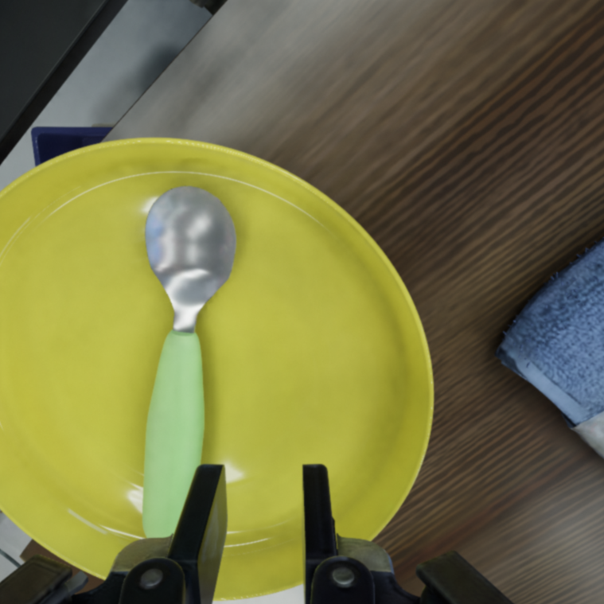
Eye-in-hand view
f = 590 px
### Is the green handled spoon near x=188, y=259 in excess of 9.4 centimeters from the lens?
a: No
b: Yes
b

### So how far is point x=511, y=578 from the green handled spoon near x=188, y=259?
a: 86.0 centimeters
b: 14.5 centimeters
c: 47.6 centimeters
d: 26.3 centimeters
d

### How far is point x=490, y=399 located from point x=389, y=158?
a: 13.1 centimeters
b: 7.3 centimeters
a

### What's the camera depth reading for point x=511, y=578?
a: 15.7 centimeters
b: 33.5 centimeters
b

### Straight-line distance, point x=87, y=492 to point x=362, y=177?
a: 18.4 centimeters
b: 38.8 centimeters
a

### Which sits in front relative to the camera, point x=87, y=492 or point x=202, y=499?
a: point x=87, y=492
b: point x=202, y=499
b

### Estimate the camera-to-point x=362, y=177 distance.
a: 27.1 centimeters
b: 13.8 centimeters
a

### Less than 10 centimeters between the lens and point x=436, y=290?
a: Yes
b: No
b

